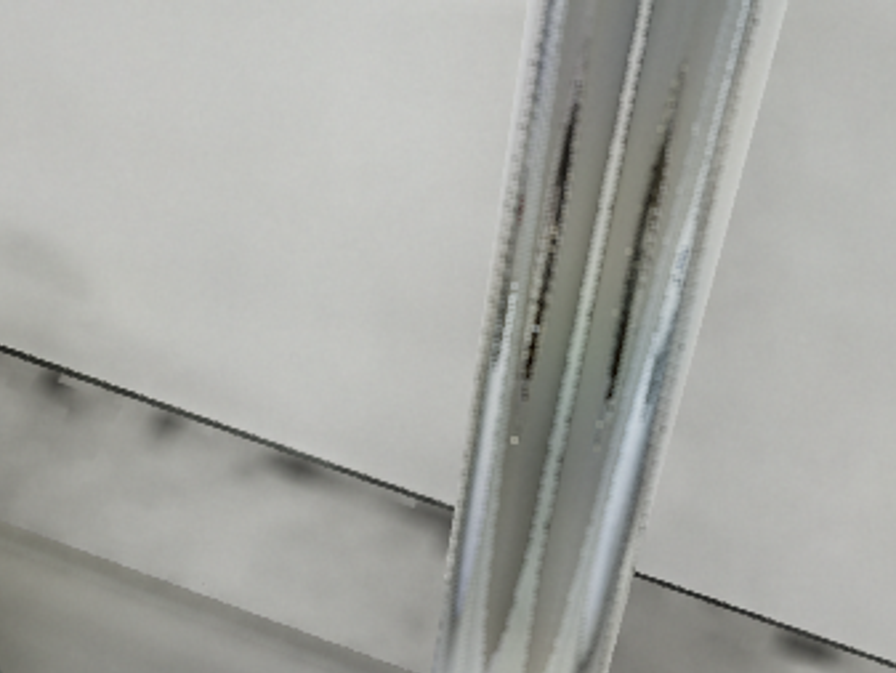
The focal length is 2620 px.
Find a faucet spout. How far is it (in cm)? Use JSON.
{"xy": [650, 219], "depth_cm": 20.9}
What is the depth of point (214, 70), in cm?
35.4
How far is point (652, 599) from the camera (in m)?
0.417
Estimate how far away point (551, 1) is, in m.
0.195
